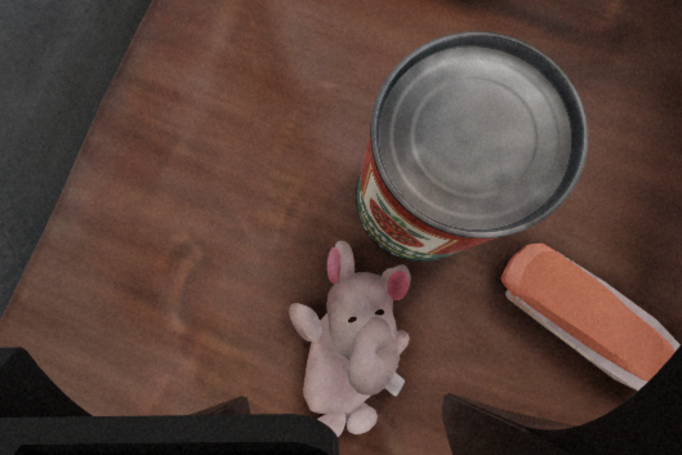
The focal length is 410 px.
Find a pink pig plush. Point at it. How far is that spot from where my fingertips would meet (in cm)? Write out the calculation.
Where the fingertips would meet: pixel (345, 404), depth: about 15.5 cm
Pink pig plush: pixel (342, 362), depth: about 18.3 cm
Forward = object depth - fingertip depth = 18.3 - 15.5 = 2.8 cm
Right of the fingertips: about 0.0 cm
Down from the fingertips: about -0.8 cm
Straight-line distance = sqrt(forward^2 + right^2 + down^2) = sqrt(2.8^2 + 0.0^2 + (-0.8)^2) = 2.9 cm
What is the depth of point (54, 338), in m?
0.20
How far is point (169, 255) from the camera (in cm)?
20.1
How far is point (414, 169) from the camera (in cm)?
12.3
